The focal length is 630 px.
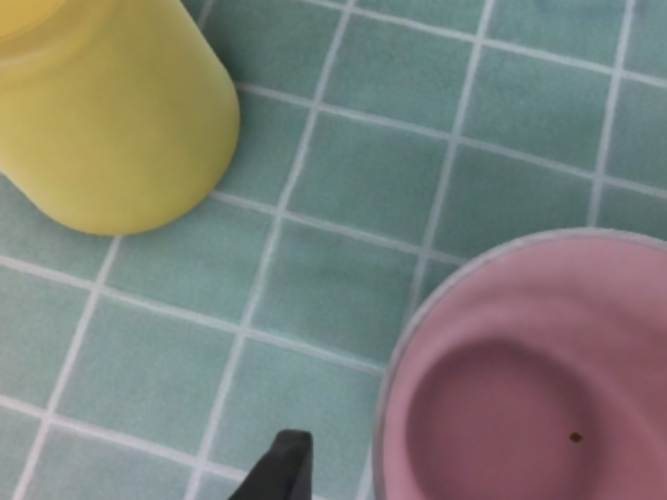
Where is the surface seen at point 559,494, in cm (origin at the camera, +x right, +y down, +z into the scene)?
(6.2, 6.6, 17.3)

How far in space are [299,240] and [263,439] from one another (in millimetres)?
60

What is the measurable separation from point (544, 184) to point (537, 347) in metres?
0.052

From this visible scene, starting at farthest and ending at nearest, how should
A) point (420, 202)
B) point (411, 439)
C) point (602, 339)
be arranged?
point (420, 202) > point (411, 439) > point (602, 339)

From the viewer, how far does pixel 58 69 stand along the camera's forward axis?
0.126m

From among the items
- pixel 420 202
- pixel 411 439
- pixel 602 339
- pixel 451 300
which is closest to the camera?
pixel 451 300

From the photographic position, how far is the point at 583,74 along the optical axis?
20.7 centimetres

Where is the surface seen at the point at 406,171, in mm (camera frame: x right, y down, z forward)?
(23, -25, 199)

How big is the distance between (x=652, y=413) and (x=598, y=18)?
13.5 centimetres

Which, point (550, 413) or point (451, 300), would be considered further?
point (550, 413)

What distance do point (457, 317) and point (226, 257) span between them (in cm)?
8.4

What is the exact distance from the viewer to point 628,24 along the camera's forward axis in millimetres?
211

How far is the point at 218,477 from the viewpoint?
7.12 inches

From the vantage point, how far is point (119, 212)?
182mm

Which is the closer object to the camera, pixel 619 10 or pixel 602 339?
pixel 602 339

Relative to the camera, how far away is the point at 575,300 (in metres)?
0.140

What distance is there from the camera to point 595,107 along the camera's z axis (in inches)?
8.05

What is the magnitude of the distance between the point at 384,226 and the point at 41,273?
4.24 inches

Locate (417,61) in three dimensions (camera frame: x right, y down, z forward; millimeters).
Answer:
(28, -64, 210)

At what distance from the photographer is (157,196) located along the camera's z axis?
0.182 metres

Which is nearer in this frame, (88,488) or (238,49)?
(88,488)

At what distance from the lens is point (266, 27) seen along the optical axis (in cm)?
21.3

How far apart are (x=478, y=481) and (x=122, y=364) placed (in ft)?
0.352
